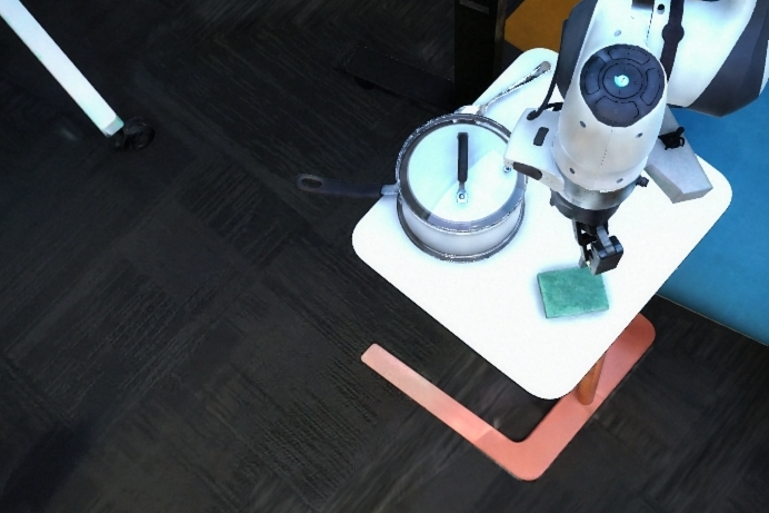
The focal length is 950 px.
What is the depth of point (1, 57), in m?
2.235
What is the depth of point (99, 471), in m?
1.831
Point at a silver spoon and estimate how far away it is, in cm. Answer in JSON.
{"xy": [548, 67], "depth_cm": 136.4}
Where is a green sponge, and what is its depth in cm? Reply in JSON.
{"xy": [567, 299], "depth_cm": 121.3}
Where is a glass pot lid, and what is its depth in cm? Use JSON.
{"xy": [472, 173], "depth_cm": 118.8}
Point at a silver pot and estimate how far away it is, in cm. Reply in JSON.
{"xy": [483, 246], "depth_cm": 124.2}
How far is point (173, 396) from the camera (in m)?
1.874
